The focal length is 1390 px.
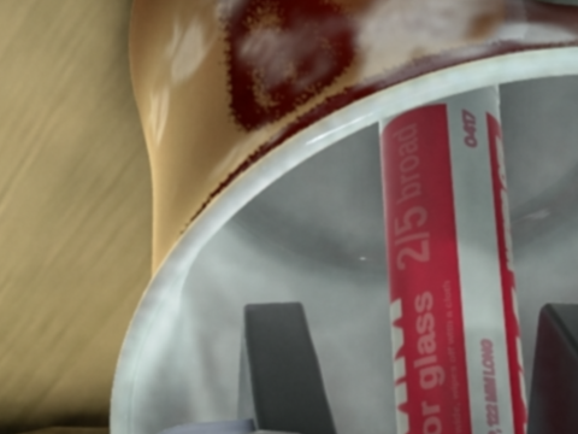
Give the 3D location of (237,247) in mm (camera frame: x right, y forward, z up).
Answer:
(-9, 231, -5)

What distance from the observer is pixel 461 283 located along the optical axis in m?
0.189

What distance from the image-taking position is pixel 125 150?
0.787 feet

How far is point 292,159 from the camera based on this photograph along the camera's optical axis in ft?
0.435

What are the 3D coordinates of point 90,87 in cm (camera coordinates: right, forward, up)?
(-3.3, 23.2, 2.2)

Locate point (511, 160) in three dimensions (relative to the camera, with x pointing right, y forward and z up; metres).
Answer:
(0.037, 0.238, 0.009)

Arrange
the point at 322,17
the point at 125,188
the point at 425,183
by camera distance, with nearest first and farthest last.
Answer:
the point at 322,17, the point at 425,183, the point at 125,188

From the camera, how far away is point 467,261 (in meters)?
0.191

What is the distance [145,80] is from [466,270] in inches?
2.19

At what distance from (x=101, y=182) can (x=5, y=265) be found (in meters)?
0.026

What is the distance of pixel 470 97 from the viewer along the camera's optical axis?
8.06 inches

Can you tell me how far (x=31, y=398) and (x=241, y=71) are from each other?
0.424 ft

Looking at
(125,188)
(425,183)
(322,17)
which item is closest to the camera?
(322,17)

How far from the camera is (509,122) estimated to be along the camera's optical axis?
0.234 m

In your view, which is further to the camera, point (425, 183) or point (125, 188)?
point (125, 188)

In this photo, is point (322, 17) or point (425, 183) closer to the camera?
point (322, 17)

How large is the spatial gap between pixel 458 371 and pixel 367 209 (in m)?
0.063

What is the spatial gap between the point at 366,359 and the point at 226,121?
7.6 centimetres

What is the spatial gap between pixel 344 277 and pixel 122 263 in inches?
1.64

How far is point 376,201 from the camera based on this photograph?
241mm

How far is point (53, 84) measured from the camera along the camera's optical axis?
23.2 cm

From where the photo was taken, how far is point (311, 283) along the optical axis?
0.238m
